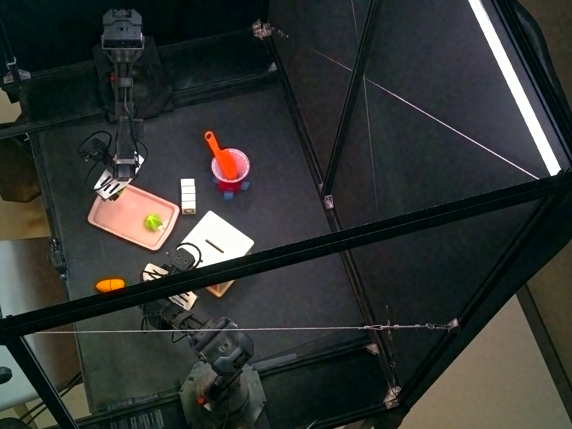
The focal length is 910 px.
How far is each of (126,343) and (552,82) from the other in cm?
144.2

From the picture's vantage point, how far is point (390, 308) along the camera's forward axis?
7.341 feet

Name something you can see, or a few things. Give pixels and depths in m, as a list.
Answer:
- round container (225, 185): 2.483 m
- orange utensil (227, 156): 2.482 m

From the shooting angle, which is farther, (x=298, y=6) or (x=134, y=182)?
(x=134, y=182)

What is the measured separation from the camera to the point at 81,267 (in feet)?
7.946

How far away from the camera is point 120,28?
2.205 m

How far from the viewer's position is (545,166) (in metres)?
1.320

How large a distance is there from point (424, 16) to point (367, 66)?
35.8 centimetres

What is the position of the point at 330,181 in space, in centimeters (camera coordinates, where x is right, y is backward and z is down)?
(12.0, -245.2, -8.8)

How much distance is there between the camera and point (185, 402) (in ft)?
7.403

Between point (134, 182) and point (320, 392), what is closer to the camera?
point (320, 392)

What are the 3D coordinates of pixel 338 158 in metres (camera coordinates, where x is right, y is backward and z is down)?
(0.134, -2.324, -0.142)

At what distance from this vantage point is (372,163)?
6.731 feet

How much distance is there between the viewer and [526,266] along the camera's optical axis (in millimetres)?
1452

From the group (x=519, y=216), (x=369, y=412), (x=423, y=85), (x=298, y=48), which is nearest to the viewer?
(x=519, y=216)

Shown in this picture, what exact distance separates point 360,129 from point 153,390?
838 mm

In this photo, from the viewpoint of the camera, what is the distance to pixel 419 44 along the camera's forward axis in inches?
64.85

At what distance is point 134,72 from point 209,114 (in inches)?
9.96
